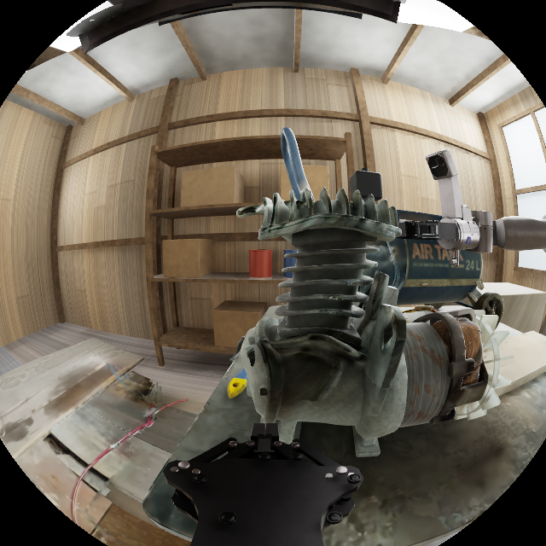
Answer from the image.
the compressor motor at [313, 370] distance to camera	0.157m
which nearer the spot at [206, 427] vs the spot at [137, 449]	the spot at [206, 427]
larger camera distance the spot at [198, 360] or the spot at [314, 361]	the spot at [198, 360]
